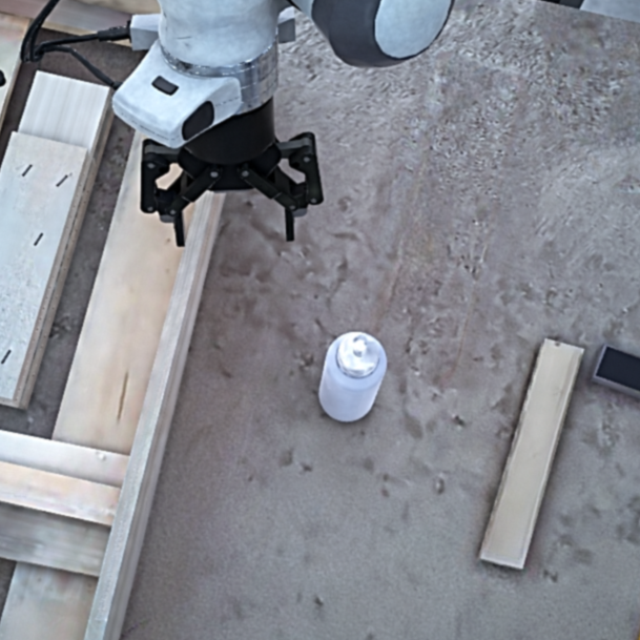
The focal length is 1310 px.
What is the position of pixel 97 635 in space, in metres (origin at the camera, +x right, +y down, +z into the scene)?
(-0.187, 0.265, 1.103)

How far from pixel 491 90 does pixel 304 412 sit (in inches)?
16.14

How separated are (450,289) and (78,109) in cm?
41.7

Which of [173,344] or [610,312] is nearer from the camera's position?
[173,344]

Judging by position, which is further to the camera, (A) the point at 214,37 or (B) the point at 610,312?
(B) the point at 610,312

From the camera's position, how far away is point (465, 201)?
4.513 feet

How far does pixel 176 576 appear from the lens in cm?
124.4

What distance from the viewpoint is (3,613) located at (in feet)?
3.89

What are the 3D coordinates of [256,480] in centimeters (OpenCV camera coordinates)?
(-6.1, 15.6, 127.7)

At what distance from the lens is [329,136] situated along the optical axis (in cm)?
138.8

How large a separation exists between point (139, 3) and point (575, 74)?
47.3 centimetres

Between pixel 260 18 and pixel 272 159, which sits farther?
pixel 272 159

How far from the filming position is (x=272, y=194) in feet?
3.53

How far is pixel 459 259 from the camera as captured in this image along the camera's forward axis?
1.36 meters

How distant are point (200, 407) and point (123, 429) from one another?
88 millimetres

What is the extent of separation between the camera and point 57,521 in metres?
1.20

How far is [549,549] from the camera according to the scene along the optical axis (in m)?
1.27
